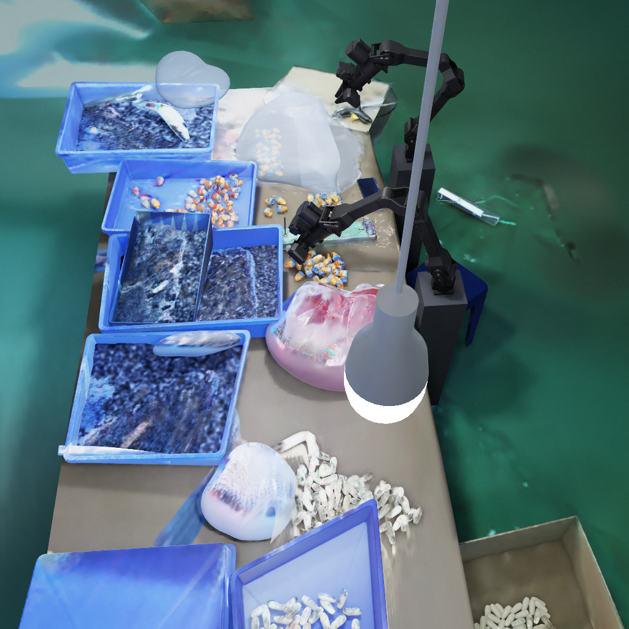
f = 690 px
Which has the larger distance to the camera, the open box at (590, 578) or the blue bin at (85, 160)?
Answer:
blue bin
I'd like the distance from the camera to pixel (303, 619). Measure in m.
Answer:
1.58
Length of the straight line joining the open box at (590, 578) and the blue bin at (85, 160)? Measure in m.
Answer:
2.17
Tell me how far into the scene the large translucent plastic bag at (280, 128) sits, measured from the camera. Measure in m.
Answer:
2.48
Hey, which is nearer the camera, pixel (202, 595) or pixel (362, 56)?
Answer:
pixel (202, 595)
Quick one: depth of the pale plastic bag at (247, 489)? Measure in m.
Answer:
1.72
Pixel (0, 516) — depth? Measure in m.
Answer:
2.51
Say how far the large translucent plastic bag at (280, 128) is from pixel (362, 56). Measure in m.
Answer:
0.41
